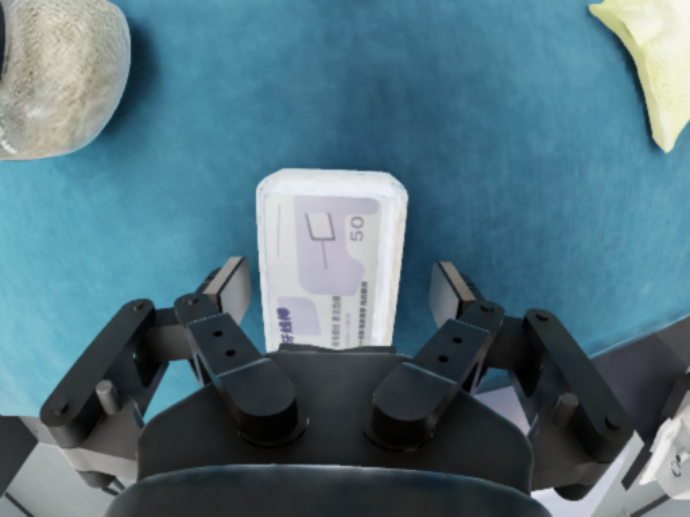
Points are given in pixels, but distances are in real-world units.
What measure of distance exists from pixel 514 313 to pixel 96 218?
0.816 feet

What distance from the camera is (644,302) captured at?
18.4 centimetres

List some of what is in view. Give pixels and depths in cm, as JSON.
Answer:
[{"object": "plastic box", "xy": [336, 216], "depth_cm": 13.3}]

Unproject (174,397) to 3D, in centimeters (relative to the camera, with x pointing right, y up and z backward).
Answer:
(-12.3, -10.1, -21.9)

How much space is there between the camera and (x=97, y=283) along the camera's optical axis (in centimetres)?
18.3

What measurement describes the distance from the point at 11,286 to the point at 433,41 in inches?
12.96

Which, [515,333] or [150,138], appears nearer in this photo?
[515,333]

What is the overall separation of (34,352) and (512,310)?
0.372 meters

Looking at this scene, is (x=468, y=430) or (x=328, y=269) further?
(x=328, y=269)

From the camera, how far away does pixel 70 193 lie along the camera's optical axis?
16.0cm

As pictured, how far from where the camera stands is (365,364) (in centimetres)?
8.3

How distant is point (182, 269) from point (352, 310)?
0.098 meters

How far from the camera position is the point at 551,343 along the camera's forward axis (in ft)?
0.284

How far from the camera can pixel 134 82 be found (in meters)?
0.138

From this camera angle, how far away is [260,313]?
0.615 ft

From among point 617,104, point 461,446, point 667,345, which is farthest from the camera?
point 667,345

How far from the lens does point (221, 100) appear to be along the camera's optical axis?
0.143m

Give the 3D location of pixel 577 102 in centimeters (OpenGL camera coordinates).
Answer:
(11.8, 7.9, -13.9)
